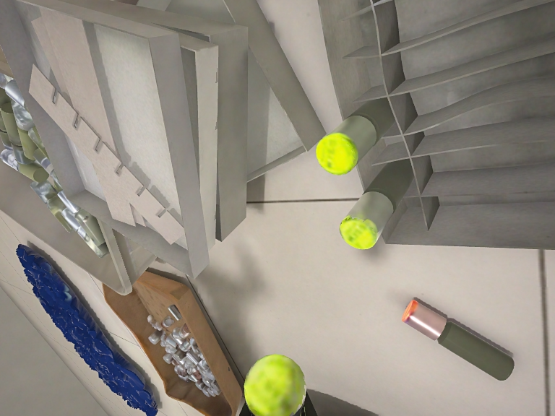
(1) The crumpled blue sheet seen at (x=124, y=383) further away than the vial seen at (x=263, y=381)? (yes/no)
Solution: Yes.
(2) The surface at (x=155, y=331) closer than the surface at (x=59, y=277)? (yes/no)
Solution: Yes.
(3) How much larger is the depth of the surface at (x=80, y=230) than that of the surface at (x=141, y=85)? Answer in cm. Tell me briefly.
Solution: Depth difference is 20.9 cm.
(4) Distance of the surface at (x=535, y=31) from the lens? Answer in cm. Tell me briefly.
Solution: 15.3 cm, roughly.
